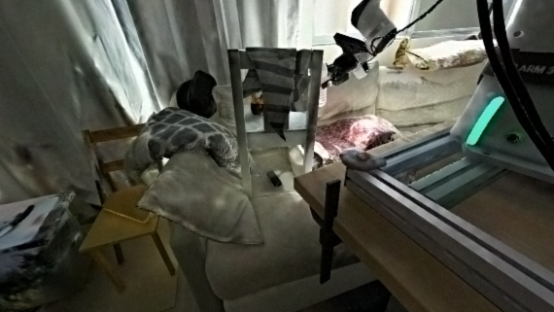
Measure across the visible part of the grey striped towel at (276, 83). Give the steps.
Real span ~ 22.2 cm
Endpoints: (273, 128), (279, 47)
Span in the image = sqrt((279 - 273)**2 + (128 - 47)**2) = 81 px
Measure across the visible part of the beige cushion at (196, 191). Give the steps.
Real span ~ 31.8 cm
Endpoints: (158, 174), (256, 219)
Span in the image = sqrt((256 - 158)**2 + (219 - 174)**2) = 108 px
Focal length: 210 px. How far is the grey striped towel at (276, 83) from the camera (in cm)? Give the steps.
Depth = focal length * real span / span in the image = 210 * 22.2 / 81 = 57.6 cm
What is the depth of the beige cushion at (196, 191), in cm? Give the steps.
Depth = focal length * real span / span in the image = 210 * 31.8 / 108 = 61.8 cm
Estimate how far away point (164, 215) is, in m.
0.49
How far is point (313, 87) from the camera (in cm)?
63.7
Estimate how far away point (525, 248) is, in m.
0.24
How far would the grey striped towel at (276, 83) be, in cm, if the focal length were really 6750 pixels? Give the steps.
Depth = focal length * real span / span in the image = 6750 * 22.2 / 81 = 1850.0 cm
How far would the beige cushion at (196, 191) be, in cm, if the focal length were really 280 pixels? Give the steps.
Depth = focal length * real span / span in the image = 280 * 31.8 / 108 = 82.4 cm
